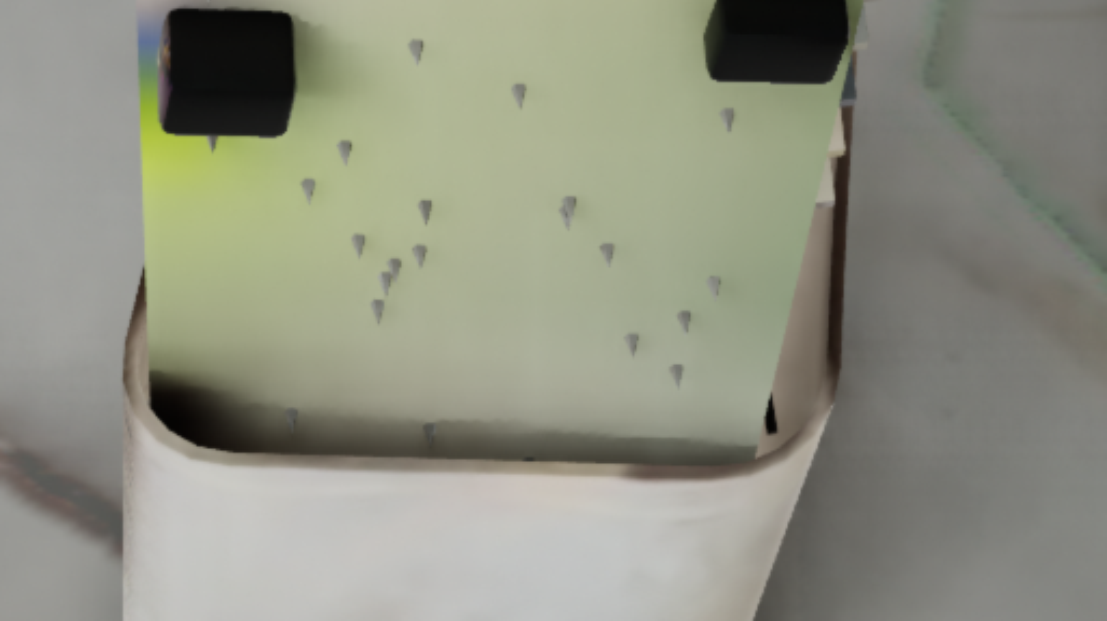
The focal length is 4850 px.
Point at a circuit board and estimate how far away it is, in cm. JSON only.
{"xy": [616, 162], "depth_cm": 53.3}
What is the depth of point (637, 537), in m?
0.585
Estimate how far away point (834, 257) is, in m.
0.602
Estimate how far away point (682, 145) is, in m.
0.530
